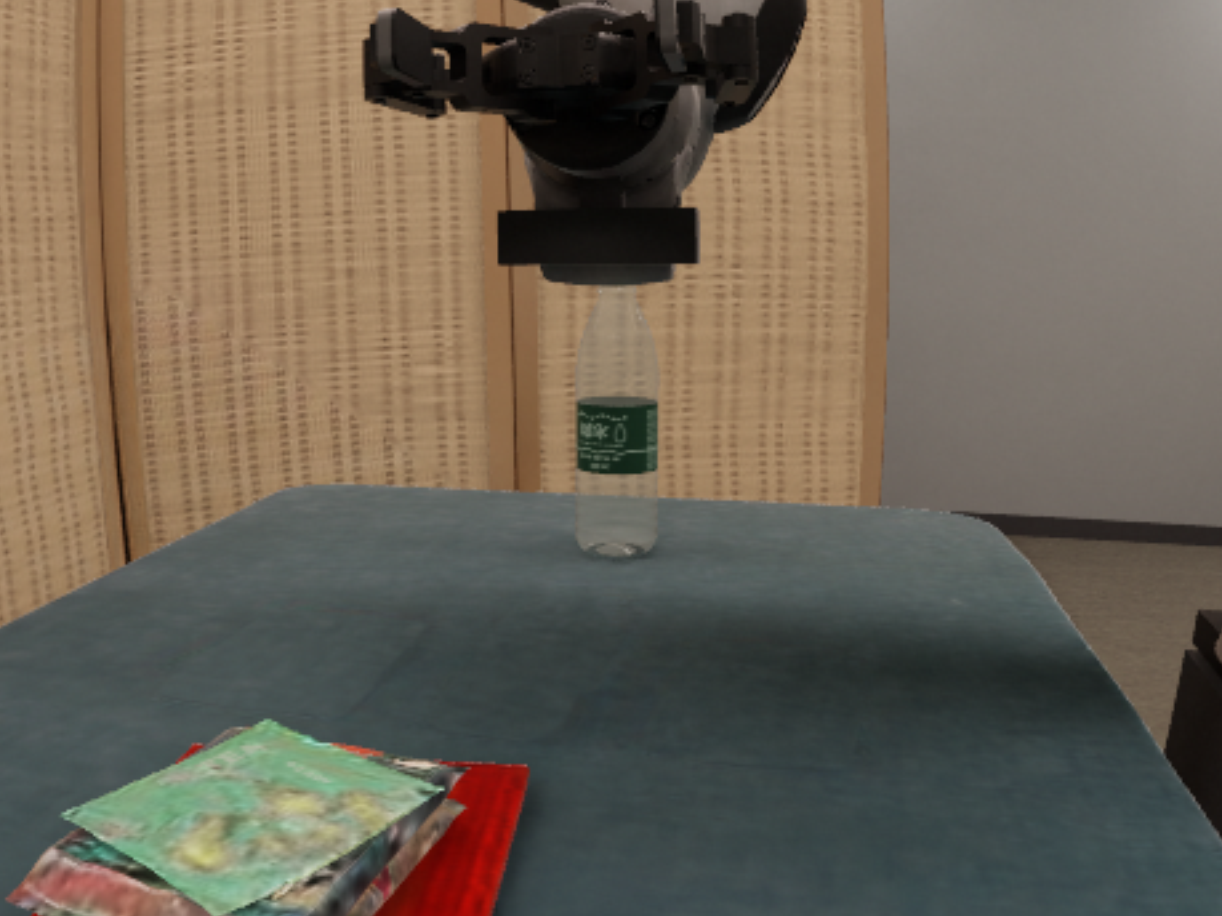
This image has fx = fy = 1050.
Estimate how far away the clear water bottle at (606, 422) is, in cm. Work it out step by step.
True size ≈ 6.2 cm
Opposite edges: (575, 422), (657, 422)
Size in pixels = 657 − 575 = 82 px
Distance from the camera = focal length × true size / size in pixels = 1050 × 6.2 / 82 = 79.4 cm
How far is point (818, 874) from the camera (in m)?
0.366
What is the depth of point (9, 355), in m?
1.068
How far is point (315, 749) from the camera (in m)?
0.377
